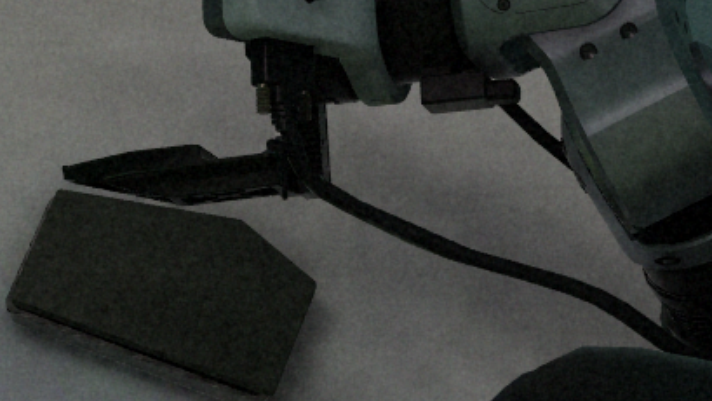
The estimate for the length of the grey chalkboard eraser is 0.11 metres.
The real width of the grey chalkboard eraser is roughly 0.07 metres.
